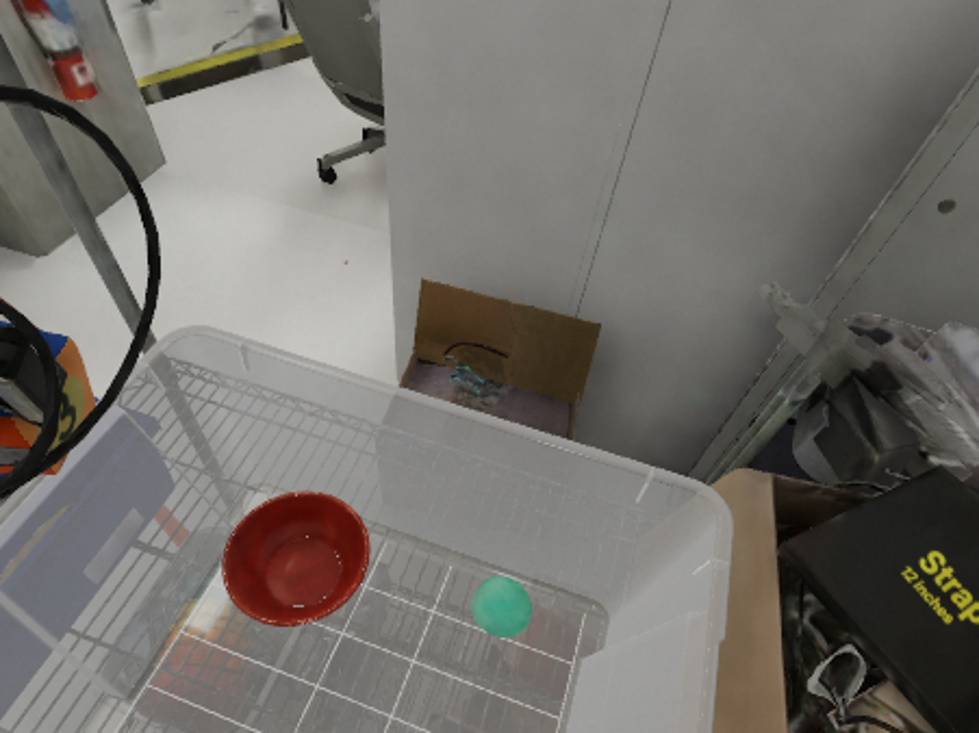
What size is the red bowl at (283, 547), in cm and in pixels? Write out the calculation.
True size ≈ 15.9 cm
Edges: (243, 611), (349, 505)
Apparent size = √((349 − 243)² + (611 − 505)²) = 150 px
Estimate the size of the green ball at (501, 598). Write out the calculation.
True size ≈ 6.3 cm
Edges: (501, 576), (501, 637)
Apparent size = 637 − 576 = 61 px
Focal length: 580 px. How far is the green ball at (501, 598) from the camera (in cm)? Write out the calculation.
Distance from the camera = focal length × true size ÷ apparent size = 580 × 6.3 ÷ 61 = 59.9 cm
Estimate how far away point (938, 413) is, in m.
0.73
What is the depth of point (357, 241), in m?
2.19
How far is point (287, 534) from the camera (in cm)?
69.9
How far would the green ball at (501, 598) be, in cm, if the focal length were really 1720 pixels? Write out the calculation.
Distance from the camera = focal length × true size ÷ apparent size = 1720 × 6.3 ÷ 61 = 177.6 cm
